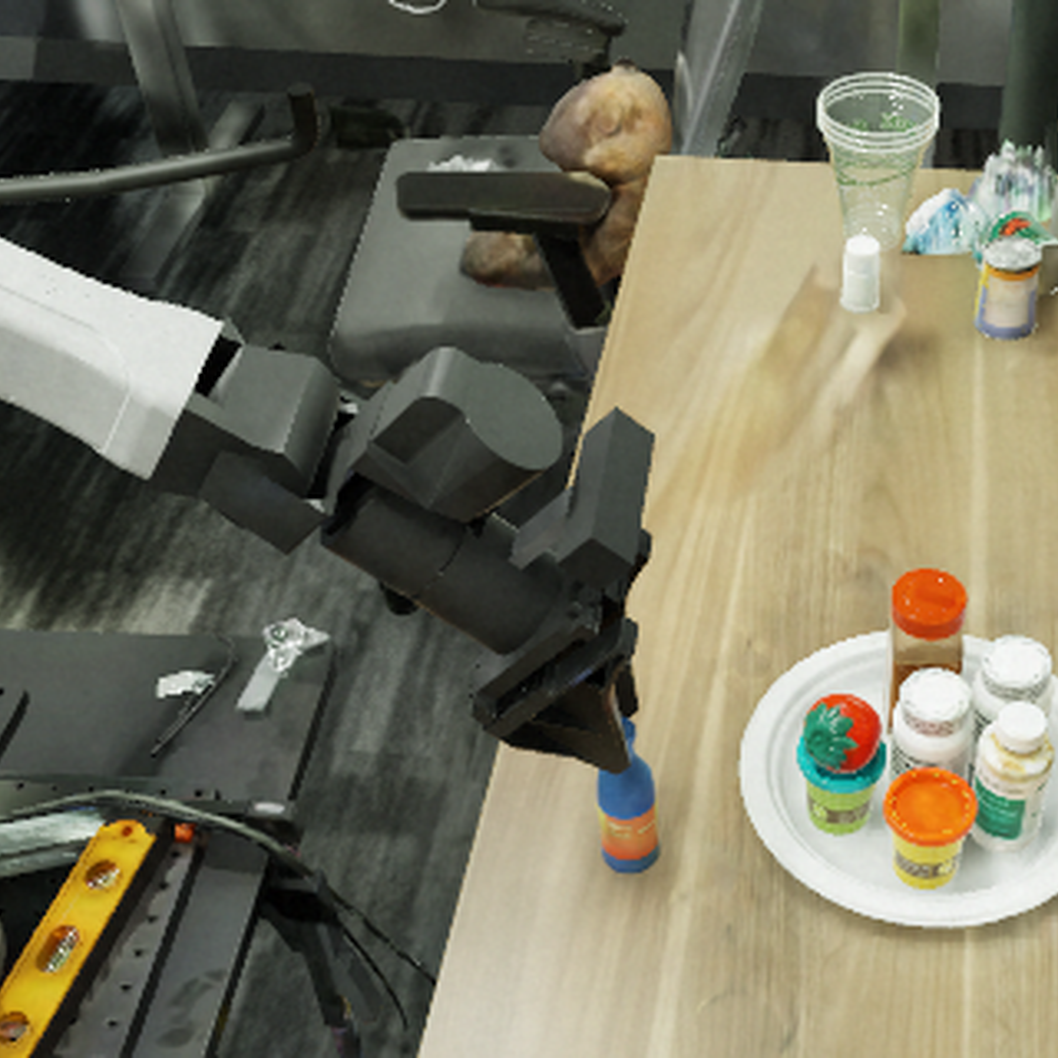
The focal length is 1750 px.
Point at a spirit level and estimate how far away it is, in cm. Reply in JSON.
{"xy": [41, 970], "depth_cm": 108.6}
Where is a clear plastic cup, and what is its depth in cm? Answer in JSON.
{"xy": [844, 104], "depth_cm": 140.3}
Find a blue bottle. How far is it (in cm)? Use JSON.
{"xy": [623, 831], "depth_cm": 96.2}
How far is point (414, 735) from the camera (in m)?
2.44
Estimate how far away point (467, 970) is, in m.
0.94
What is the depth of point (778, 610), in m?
1.14
